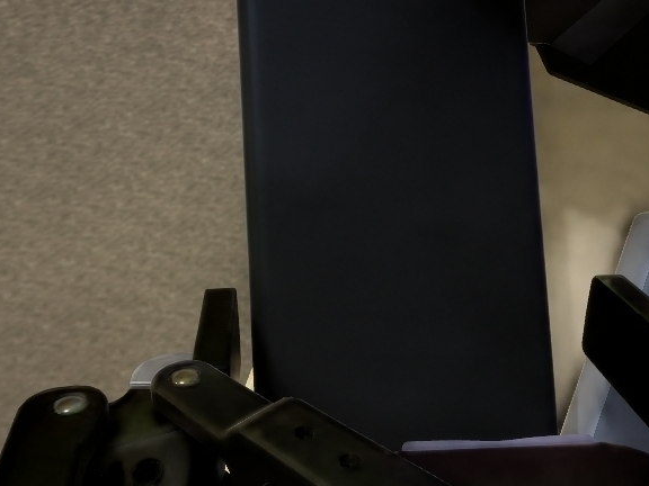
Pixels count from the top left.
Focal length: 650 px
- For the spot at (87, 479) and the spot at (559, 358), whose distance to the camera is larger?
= spot at (559, 358)
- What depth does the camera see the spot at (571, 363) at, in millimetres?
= 212
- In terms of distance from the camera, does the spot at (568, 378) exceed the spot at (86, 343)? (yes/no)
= no
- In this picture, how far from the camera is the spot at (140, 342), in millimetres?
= 913
